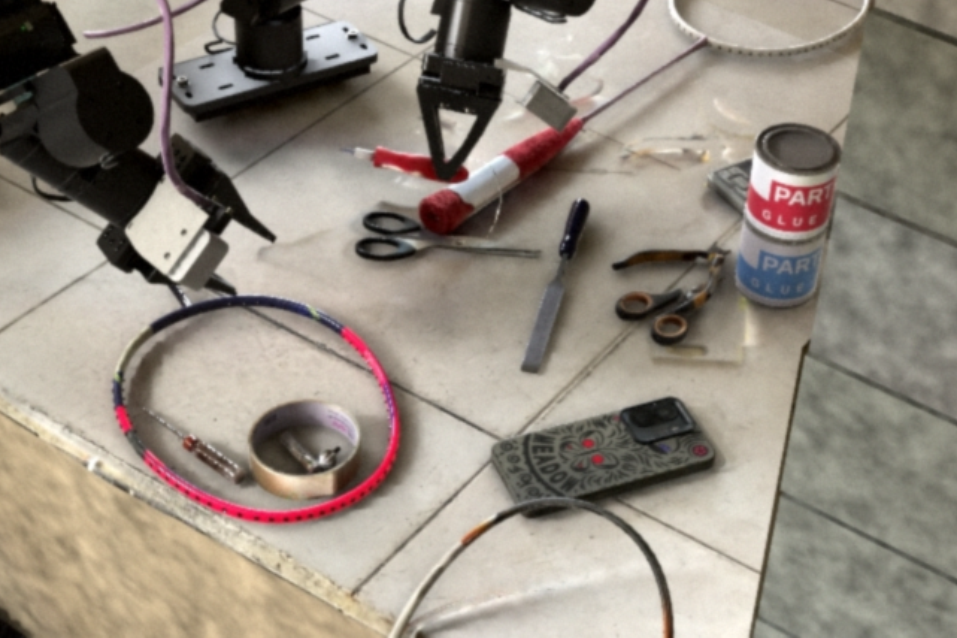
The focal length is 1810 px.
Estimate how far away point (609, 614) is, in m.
1.270
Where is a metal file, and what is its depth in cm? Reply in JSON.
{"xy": [544, 332], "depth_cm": 149.7}
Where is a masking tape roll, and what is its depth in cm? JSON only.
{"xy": [312, 410], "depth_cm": 138.1}
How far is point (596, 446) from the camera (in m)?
1.386
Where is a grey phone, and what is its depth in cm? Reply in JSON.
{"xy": [533, 459], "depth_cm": 136.8}
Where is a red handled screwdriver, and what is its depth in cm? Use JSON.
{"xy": [409, 166], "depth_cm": 149.9}
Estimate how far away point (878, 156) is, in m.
0.826
